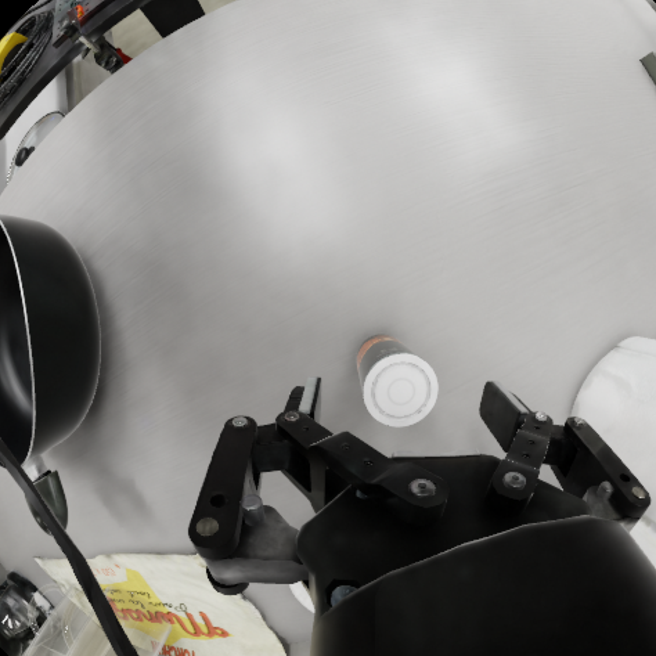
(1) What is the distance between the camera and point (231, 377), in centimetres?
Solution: 25.8 cm.
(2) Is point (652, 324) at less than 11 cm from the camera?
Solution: No.
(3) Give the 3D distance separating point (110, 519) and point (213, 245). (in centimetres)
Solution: 36.5 cm.
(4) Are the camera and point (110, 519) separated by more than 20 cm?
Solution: Yes.
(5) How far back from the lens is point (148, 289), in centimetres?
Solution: 25.4 cm.
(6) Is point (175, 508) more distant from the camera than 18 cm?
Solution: Yes.
